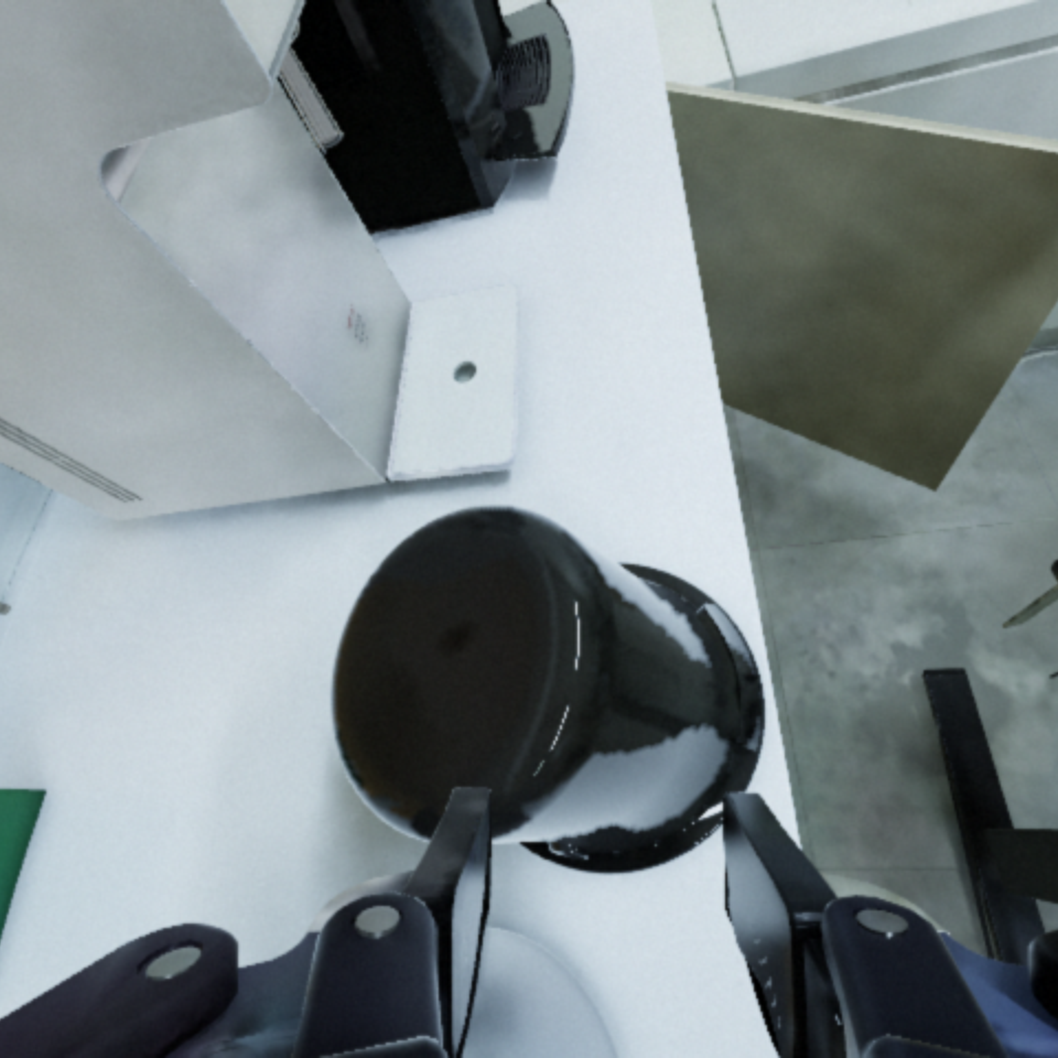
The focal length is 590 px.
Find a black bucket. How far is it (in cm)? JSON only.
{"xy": [463, 657], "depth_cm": 21.1}
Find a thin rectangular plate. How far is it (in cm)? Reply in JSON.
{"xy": [468, 468], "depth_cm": 40.8}
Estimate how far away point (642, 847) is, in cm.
29.6
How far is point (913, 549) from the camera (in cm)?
118.2
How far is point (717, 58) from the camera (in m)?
0.82
